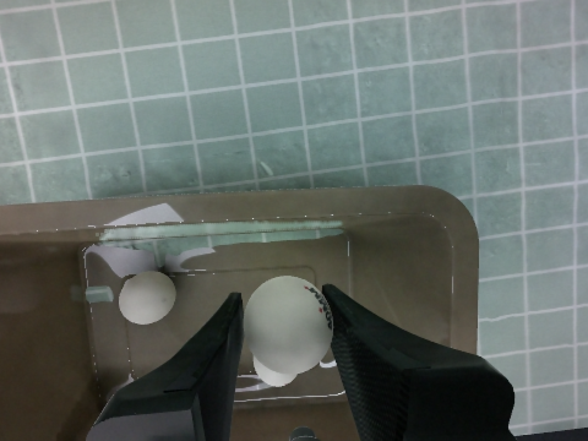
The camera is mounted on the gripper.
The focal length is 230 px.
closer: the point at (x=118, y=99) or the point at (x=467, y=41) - the point at (x=118, y=99)
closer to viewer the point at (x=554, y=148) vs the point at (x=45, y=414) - the point at (x=45, y=414)
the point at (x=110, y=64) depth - 170 mm
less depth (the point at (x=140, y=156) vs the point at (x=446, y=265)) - the point at (x=446, y=265)
